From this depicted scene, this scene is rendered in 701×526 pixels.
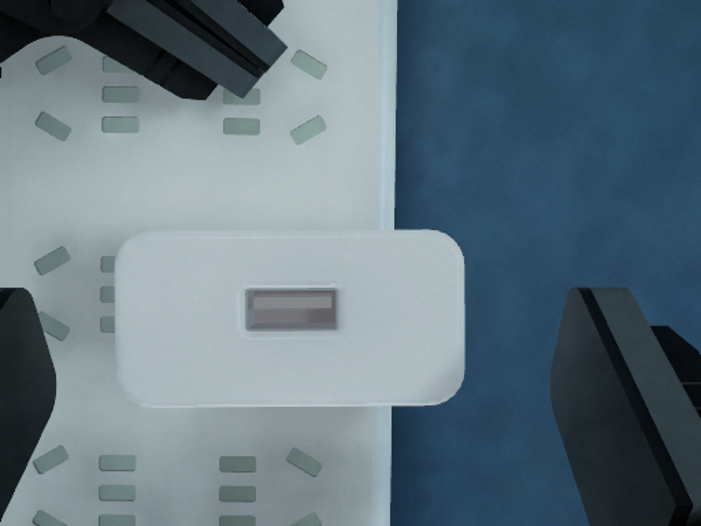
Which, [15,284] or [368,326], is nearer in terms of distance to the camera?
[368,326]

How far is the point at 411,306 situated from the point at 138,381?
0.132 feet

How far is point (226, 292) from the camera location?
0.103 m

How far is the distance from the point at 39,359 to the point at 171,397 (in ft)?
0.063

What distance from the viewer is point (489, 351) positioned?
18.5 centimetres

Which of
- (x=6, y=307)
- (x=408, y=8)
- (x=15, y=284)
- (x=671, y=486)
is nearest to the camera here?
(x=671, y=486)

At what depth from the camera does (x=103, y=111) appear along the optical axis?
0.506ft

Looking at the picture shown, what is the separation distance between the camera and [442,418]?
185mm

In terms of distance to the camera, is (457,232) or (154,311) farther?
(457,232)

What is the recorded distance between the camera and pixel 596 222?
0.607 feet

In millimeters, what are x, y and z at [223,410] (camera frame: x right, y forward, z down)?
(-27, 156, 32)

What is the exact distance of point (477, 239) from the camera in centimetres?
18.5

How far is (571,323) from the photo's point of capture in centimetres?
9.7

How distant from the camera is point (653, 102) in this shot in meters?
0.185

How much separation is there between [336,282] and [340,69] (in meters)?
0.068

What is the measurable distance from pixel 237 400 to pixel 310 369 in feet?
0.037

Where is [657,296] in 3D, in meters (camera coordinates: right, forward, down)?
(0.079, 0.186, 0.009)
